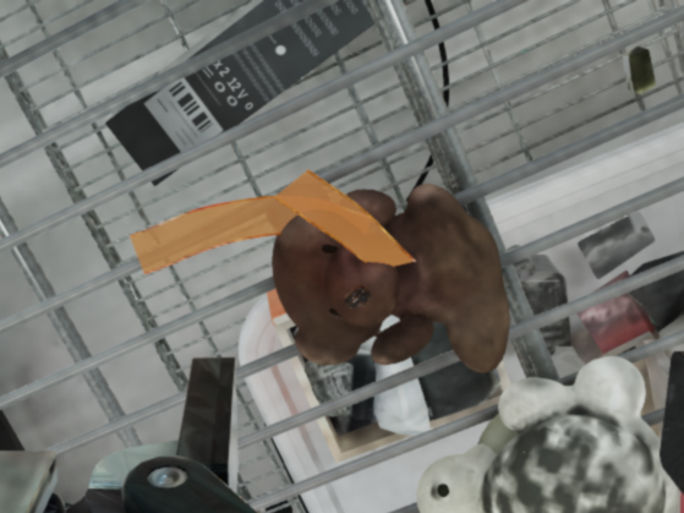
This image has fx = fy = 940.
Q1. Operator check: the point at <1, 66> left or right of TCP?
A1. left

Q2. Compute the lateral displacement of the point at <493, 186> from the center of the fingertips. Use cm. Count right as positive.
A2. 3

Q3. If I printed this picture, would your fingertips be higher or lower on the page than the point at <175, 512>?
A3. higher

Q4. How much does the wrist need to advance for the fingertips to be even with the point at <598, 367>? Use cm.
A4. 6

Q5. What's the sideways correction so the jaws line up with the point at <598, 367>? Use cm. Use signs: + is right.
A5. 5

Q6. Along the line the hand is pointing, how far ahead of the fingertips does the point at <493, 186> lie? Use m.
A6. 0.08

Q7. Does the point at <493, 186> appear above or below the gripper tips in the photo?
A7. above

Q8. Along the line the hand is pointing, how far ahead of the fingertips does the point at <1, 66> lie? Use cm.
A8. 8

